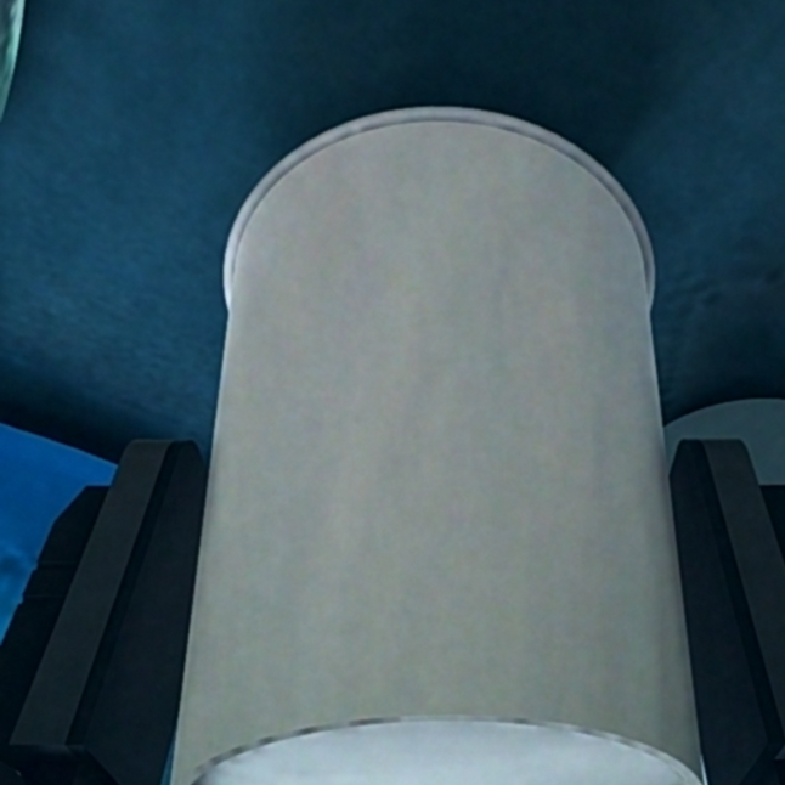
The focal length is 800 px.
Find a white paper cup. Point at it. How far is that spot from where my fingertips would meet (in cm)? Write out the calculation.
Where the fingertips would meet: at (438, 491), depth ≈ 10.4 cm
White paper cup: at (380, 506), depth ≈ 7.4 cm
Forward = object depth - fingertip depth = 7.4 - 10.4 = -3.0 cm
Right of the fingertips ≈ -0.4 cm
Down from the fingertips ≈ -0.3 cm
Distance = sqrt(forward^2 + right^2 + down^2) = sqrt((-3.0)^2 + (-0.4)^2 + (-0.3)^2) = 3.0 cm
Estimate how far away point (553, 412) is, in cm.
8.4
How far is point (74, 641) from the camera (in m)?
0.078
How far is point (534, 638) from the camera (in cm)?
6.7
